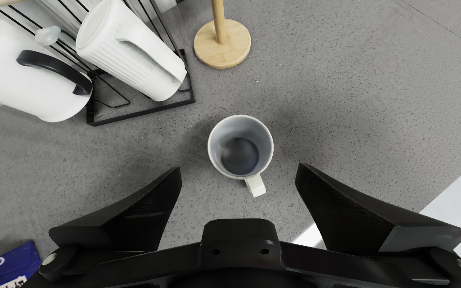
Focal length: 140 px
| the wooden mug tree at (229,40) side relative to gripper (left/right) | left |
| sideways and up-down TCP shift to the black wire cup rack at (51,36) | left: 19 cm; up: 11 cm |
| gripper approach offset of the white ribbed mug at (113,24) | 7 cm |
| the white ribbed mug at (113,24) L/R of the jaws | left |
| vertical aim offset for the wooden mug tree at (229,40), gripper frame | up: 15 cm |
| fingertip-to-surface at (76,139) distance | 37 cm |
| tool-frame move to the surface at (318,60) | right: 18 cm; up: 11 cm; forward: 26 cm |
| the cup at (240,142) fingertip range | 15 cm |
